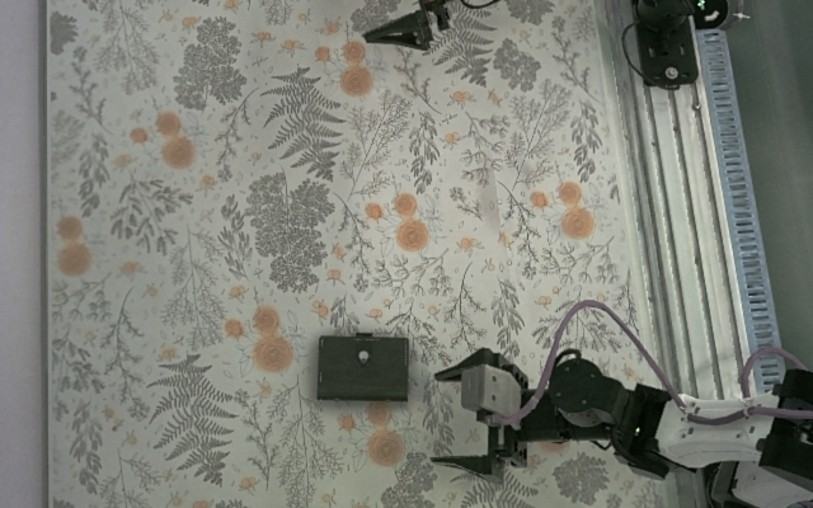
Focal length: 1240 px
estimated width of the card holder = 0.3 feet.
the card holder observed depth = 4.7 feet.
